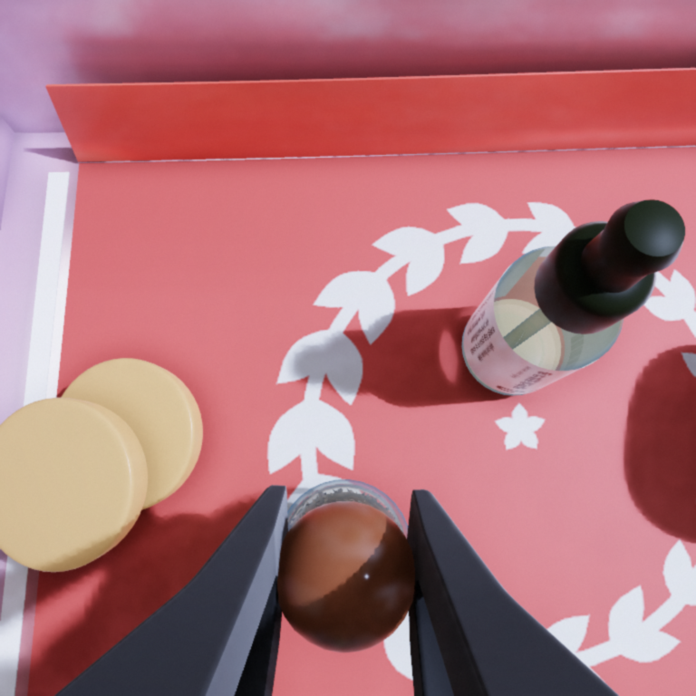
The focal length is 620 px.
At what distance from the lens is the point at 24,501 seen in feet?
0.456

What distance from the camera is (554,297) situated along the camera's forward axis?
0.112 metres

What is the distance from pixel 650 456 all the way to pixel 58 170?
0.192 m

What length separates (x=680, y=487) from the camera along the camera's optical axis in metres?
0.167

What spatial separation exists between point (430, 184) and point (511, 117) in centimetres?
2.9

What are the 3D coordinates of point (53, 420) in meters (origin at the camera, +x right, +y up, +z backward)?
(-0.067, -0.016, -0.140)

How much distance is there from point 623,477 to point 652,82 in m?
0.106

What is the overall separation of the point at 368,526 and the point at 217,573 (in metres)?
0.028

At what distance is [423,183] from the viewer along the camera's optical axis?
188mm

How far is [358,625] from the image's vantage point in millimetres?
91

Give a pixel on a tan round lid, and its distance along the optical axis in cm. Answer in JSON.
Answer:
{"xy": [57, 443], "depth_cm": 13.9}

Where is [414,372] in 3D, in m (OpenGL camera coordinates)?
(0.019, -0.007, -0.175)

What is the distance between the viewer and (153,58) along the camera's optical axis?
0.165 meters

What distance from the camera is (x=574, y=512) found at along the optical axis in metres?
0.166

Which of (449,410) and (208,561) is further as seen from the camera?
(449,410)

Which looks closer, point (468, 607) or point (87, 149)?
point (468, 607)

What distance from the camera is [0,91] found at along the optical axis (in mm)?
176

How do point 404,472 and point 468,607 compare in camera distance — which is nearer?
point 468,607
